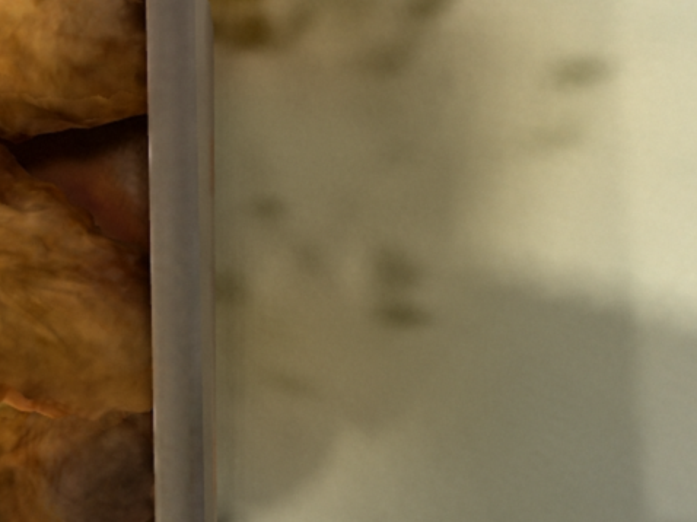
Taking depth into account, point (694, 161) and point (629, 156) are 1 cm apart.
Point (551, 13) is at a depth of 12 cm.
In this image, the depth of point (10, 22) is roughly 10 cm.
From where the picture was taken, point (629, 156) is about 12 cm away.
The range from the camera to point (185, 273) is 9 cm.
In the depth comparison of point (391, 446) and point (696, 111), the closer one is point (696, 111).
The camera sees point (694, 161) at a depth of 12 cm.
Measured point to point, point (10, 22) and point (551, 13) are 11 cm apart.
